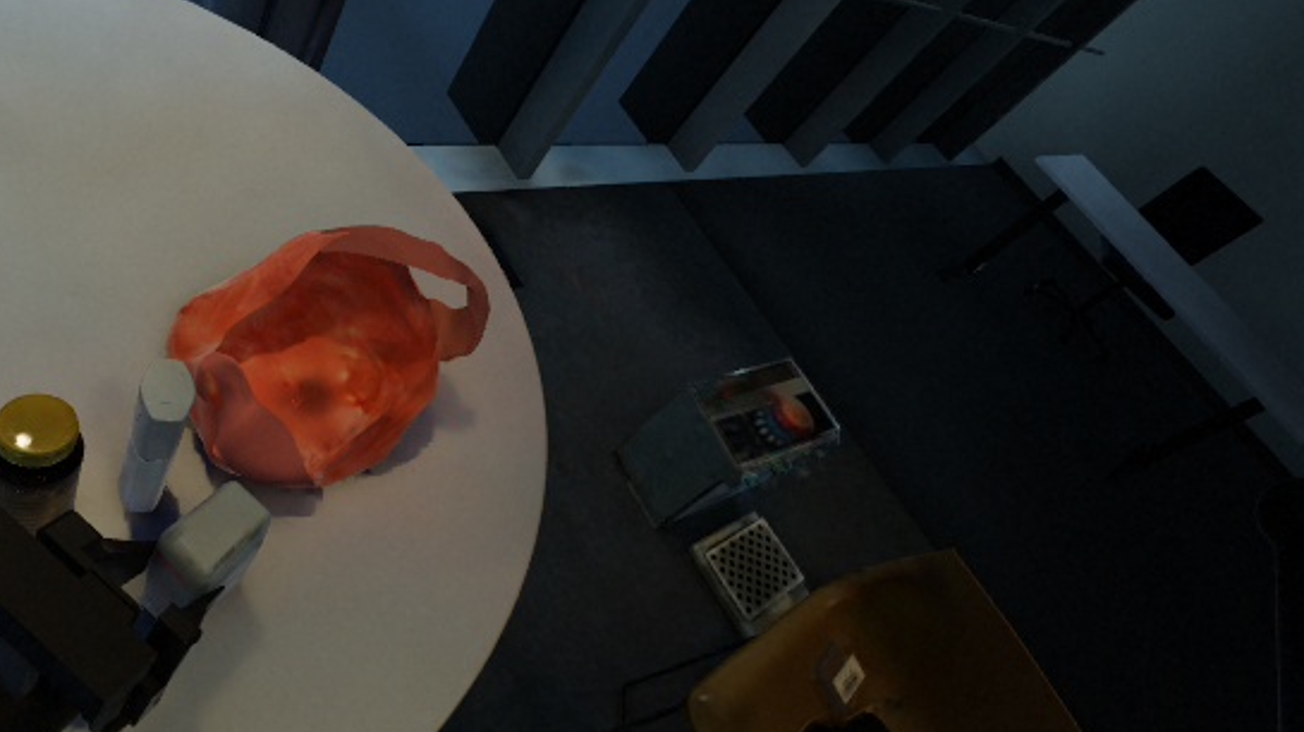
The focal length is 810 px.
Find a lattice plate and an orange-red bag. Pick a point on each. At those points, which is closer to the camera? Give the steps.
Lattice plate: at (730, 565), depth ≈ 225.7 cm
Orange-red bag: at (309, 403), depth ≈ 66.5 cm
Comparison: 66.5 < 225.7
Closer to the camera: orange-red bag
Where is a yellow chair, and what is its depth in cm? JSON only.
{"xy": [967, 673], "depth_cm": 121.7}
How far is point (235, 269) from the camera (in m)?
0.712
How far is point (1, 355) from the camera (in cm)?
56.8
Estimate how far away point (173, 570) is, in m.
0.454
